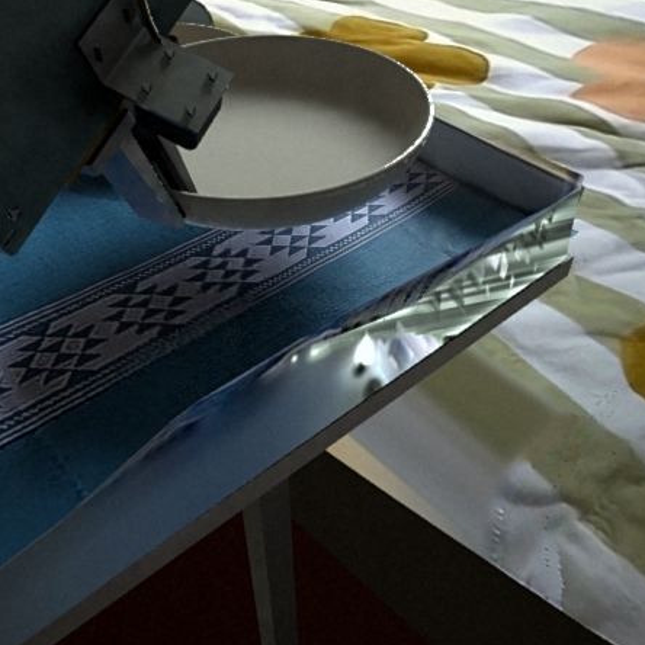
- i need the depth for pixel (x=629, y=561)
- Roughly 0.472 m from the viewpoint.
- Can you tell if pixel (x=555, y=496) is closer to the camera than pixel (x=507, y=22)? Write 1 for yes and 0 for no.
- 1
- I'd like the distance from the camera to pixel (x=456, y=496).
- I'd say 0.562 m.
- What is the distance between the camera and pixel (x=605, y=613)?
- Around 0.502 m.
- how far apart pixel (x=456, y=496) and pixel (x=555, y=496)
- My estimate is 0.084 m.
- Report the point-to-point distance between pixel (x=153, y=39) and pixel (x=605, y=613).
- roughly 0.483 m
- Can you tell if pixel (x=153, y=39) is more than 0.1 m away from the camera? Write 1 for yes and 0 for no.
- 1
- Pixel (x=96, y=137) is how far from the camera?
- The depth is 0.234 m.
